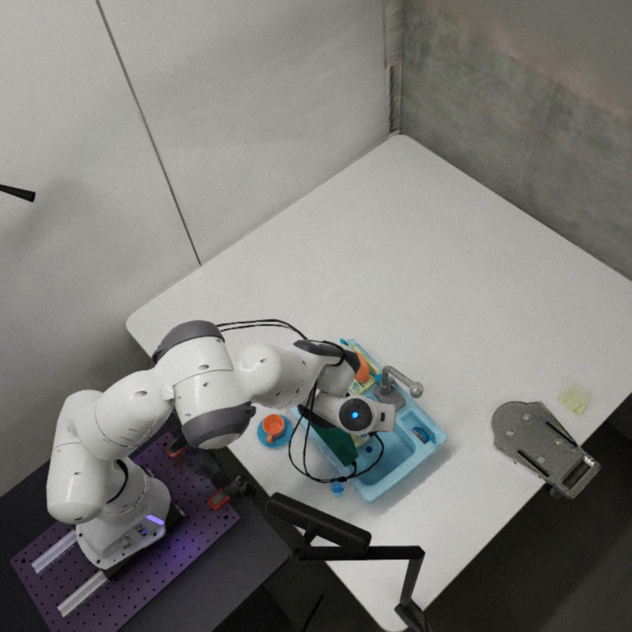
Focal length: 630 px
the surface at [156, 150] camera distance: 1.67 meters
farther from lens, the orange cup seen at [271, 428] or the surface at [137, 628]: The orange cup seen at [271, 428]
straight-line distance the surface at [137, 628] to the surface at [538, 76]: 1.70 meters
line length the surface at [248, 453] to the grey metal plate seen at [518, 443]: 0.71 meters
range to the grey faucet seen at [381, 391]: 1.61 meters
